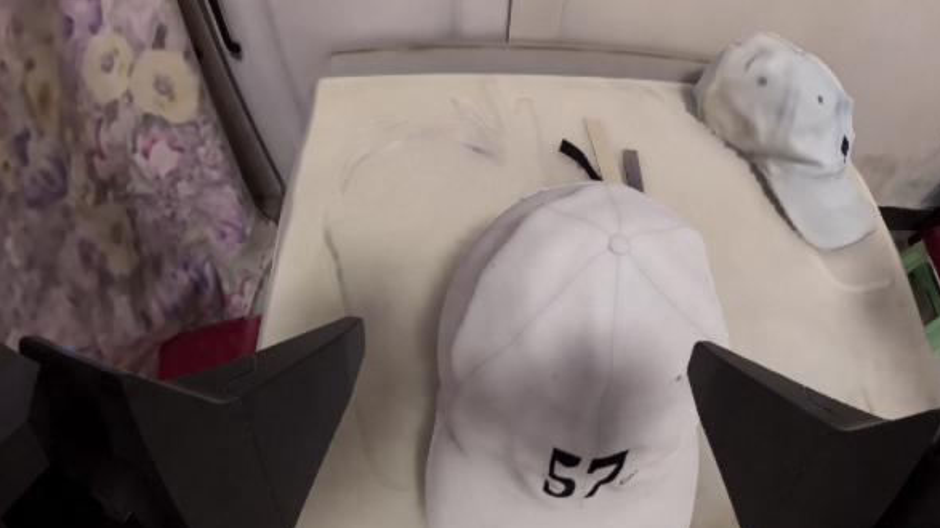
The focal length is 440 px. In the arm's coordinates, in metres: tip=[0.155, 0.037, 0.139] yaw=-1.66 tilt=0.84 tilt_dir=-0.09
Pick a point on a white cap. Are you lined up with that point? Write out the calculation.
White cap: at (583, 324)
Spot straight below the gripper: (509, 410)
Gap right in the image ~ 0.027 m
Gap up in the image ~ 0.033 m
Image right, in the arm's axes = (cos(yaw), sin(yaw)) = (cos(-1.66), sin(-1.66)) = (-0.089, -0.996)
Image up, in the arm's axes = (-sin(yaw), cos(yaw)) = (0.996, -0.089)
Move = gap right * image right + gap up * image up = 0.027 * (-0.089, -0.996) + 0.033 * (0.996, -0.089) = (0.030, -0.030) m
Target = tip + move = (0.155, 0.037) + (0.030, -0.030) = (0.185, 0.007) m
Distance to move = sqrt(0.030**2 + (-0.030)**2) = 0.042 m
Lined up (within 0.02 m)? 0.042 >= 0.02, so no
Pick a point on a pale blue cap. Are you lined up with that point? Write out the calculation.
Pale blue cap: at (793, 96)
Spot straight below the gripper: (509, 410)
Gap right in the image ~ 0.270 m
Gap up in the image ~ 0.294 m
Image right, in the arm's axes = (cos(yaw), sin(yaw)) = (cos(-1.66), sin(-1.66)) = (-0.089, -0.996)
Image up, in the arm's axes = (-sin(yaw), cos(yaw)) = (0.996, -0.089)
Move = gap right * image right + gap up * image up = 0.270 * (-0.089, -0.996) + 0.294 * (0.996, -0.089) = (0.269, -0.295) m
Target = tip + move = (0.155, 0.037) + (0.269, -0.295) = (0.424, -0.258) m
Distance to move = sqrt(0.269**2 + (-0.295)**2) = 0.399 m
Lined up (within 0.02 m)? 0.399 >= 0.02, so no
